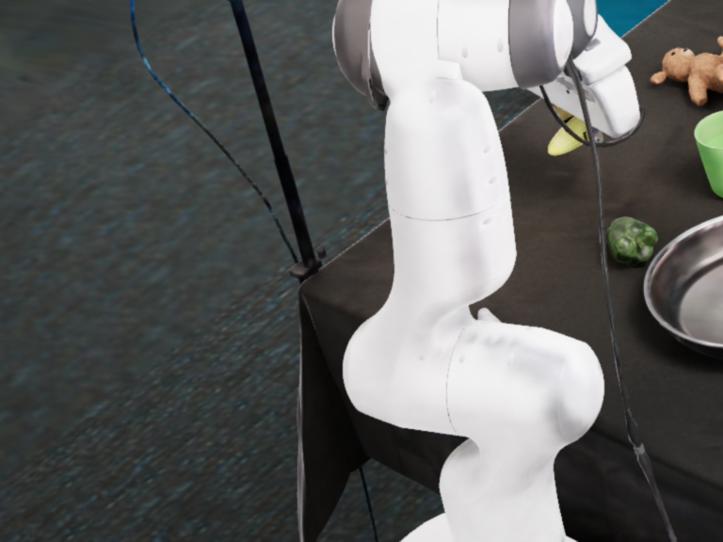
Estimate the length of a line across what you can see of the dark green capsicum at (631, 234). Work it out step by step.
True span ≈ 5.0 cm
Edge pixels: (620, 262), (638, 220)
Apparent span = √((638 − 620)² + (262 − 220)²) = 46 px
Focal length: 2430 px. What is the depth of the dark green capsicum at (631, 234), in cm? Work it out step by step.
Distance from the camera = focal length × true span / apparent span = 2430 × 5.0 / 46 = 264.1 cm
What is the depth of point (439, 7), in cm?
216.2
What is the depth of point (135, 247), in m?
3.92
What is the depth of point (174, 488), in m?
3.43
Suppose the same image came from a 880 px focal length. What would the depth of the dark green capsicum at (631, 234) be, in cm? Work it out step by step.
Distance from the camera = focal length × true span / apparent span = 880 × 5.0 / 46 = 95.7 cm
